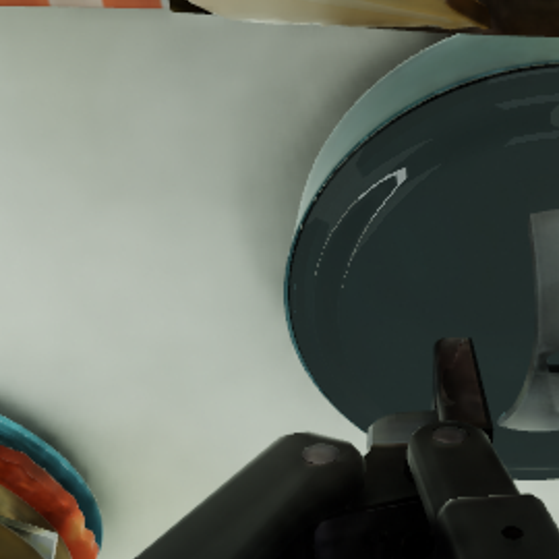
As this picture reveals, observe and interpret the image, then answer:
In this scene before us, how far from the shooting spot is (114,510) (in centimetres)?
29.4

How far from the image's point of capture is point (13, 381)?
26.1 centimetres

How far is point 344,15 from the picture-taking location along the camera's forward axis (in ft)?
0.25

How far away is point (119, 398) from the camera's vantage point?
261 millimetres

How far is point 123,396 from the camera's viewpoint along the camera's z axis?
0.852 ft

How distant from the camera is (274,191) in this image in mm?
210
